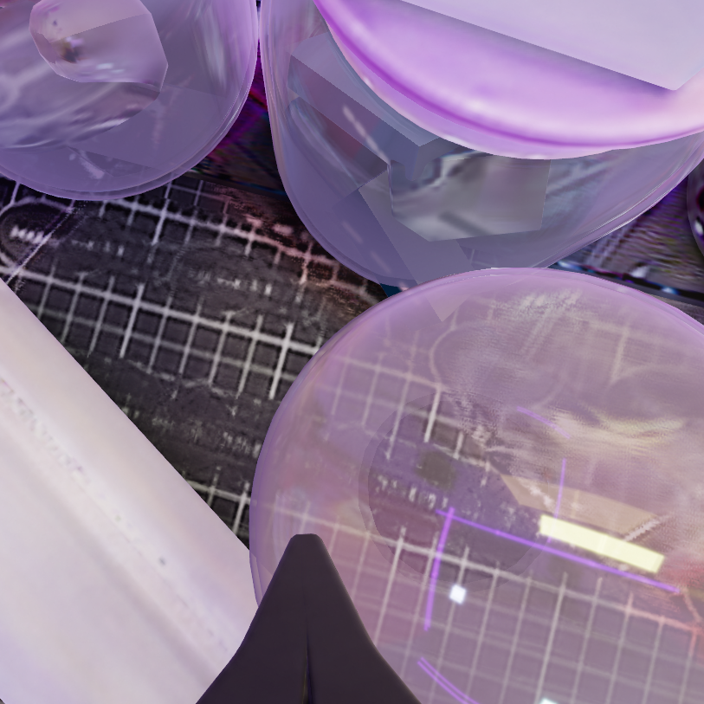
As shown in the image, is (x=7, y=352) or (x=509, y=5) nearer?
(x=509, y=5)

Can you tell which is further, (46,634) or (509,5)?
(46,634)

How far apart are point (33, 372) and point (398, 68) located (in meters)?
0.119

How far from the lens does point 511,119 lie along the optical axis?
90 mm

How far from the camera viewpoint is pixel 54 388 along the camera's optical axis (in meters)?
0.155

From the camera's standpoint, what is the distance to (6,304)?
0.543 feet

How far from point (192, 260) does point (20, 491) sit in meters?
0.088

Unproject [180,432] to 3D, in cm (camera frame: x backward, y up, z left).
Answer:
(-19.4, -2.5, 5.5)

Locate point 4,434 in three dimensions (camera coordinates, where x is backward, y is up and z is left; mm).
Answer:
(-144, -20, 84)

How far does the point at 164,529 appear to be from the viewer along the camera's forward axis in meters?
0.151

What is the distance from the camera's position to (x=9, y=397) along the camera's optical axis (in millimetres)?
147

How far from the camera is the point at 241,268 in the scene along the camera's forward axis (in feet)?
0.648

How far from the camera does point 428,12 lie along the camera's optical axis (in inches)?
3.53

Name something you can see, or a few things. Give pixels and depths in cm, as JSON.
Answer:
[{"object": "white paper roll", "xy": [113, 648], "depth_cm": 14.0}]

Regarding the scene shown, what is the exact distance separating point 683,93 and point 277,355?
0.132 meters

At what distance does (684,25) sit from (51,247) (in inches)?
7.11

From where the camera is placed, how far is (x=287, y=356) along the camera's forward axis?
197 mm
